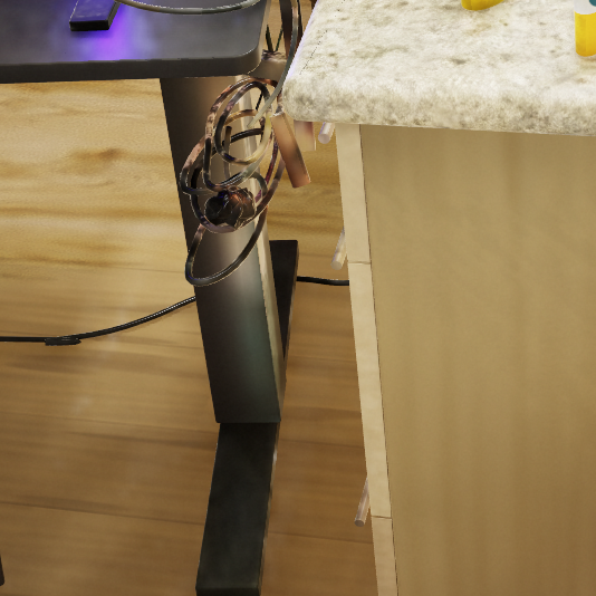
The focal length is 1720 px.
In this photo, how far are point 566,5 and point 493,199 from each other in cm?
15.0

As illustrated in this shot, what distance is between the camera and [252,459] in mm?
2017

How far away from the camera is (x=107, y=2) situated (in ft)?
4.979

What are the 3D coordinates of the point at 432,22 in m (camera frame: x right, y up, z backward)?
(0.097, 0.199, -1.245)

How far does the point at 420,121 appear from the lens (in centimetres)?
119.6

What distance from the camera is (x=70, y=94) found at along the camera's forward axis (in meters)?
2.779

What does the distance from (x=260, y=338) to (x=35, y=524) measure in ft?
1.197

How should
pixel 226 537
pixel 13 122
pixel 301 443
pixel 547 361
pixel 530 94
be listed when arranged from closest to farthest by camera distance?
pixel 530 94
pixel 547 361
pixel 226 537
pixel 301 443
pixel 13 122

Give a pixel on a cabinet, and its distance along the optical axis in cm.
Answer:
[361, 333], 137.3 cm

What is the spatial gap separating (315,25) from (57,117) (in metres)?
1.526

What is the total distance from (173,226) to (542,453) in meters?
1.163

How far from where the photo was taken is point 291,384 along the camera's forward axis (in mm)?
2211

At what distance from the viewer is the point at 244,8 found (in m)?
1.507

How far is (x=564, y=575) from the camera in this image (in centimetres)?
150.7

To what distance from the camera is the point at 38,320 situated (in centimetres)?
235.5

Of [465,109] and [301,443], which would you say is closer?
[465,109]

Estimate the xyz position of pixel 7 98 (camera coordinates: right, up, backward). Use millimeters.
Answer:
(-470, 322, -2786)

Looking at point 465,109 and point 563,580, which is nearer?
point 465,109
